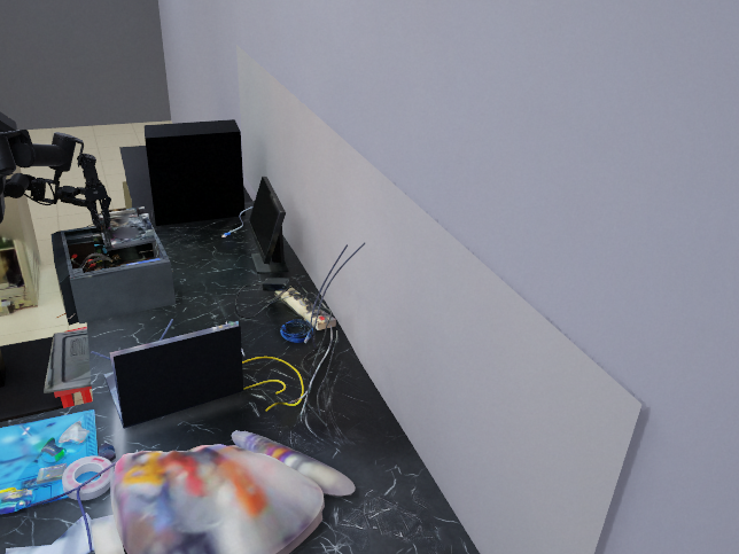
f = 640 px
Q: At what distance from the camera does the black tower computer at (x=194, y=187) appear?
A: Depth: 9.8 ft.
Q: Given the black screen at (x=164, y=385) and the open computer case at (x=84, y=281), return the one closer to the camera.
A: The black screen, I think.
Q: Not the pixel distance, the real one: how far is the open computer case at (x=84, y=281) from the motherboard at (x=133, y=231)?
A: Just about 1.0 ft.
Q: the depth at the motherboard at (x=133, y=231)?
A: About 8.0 ft.
